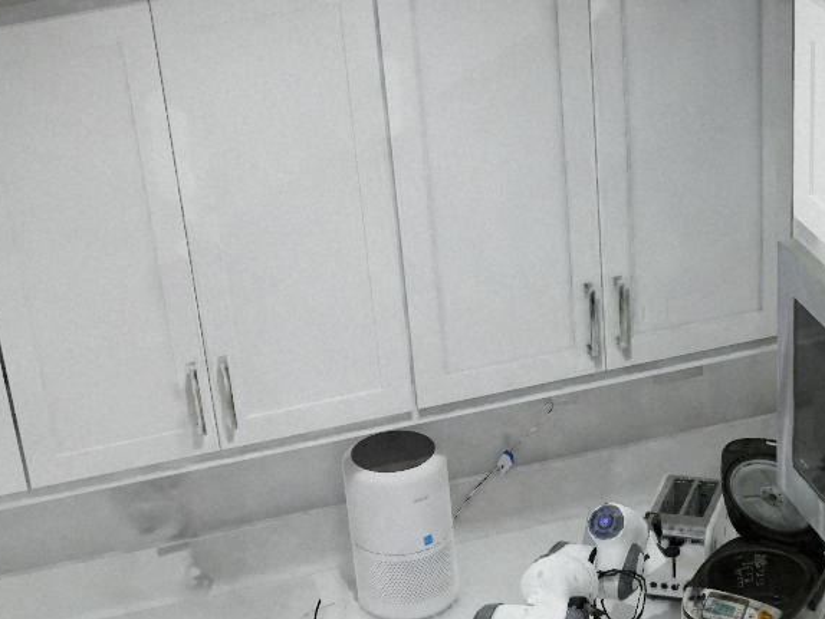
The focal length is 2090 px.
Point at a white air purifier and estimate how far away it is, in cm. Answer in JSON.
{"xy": [407, 470], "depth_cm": 426.7}
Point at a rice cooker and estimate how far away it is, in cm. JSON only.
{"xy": [746, 467], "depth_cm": 412.1}
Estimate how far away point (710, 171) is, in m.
4.000
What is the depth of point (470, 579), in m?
4.558
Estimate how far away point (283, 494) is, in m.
4.561
